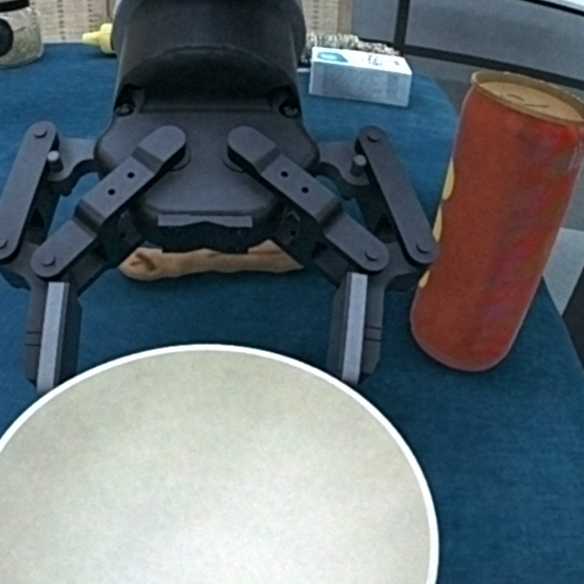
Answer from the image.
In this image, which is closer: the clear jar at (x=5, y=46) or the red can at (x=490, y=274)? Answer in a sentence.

Comparing how far the clear jar at (x=5, y=46) and the red can at (x=490, y=274) are from the camera, the nearer is the red can.

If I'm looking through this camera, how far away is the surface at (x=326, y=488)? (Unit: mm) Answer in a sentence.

Relative to the camera, the surface at (x=326, y=488) sits at a depth of 173 mm.

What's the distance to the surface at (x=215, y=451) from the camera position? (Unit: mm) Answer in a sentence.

From where the picture was taken, the surface at (x=215, y=451) is about 184 mm away.

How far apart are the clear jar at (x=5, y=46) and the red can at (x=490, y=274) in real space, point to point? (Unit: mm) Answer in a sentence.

A straight line from the clear jar at (x=5, y=46) to the red can at (x=490, y=274) would be 658 mm long.

